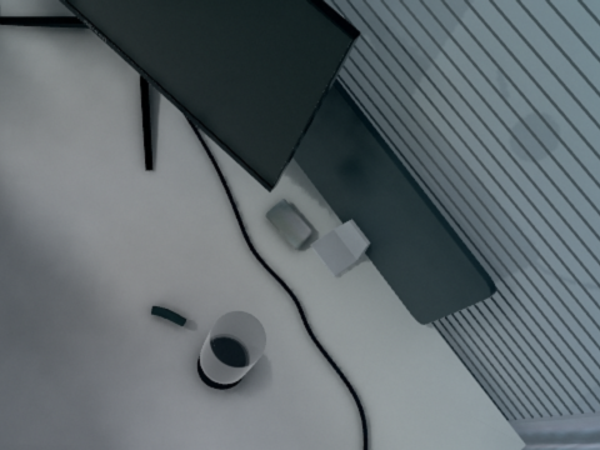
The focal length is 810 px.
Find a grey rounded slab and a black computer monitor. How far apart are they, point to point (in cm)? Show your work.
Grey rounded slab: pixel (278, 218), depth ≈ 110.9 cm
Black computer monitor: pixel (205, 64), depth ≈ 90.8 cm
Difference in the image plane ≈ 19.6 cm
Depth difference = 110.9 − 90.8 = 20.1 cm
Total distance = √(difference in the image plane² + depth difference²) = √(19.6² + 20.1²) = 28.1 cm
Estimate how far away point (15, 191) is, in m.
1.102
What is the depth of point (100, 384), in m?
1.043
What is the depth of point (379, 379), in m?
1.075
